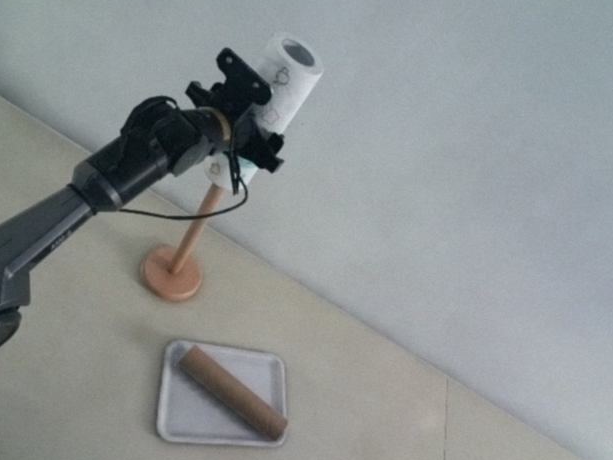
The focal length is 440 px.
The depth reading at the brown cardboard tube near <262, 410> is 84.6 cm.
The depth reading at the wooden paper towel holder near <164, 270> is 96.4 cm.
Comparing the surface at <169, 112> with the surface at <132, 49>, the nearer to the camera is the surface at <169, 112>.
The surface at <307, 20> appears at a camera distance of 76.4 cm.
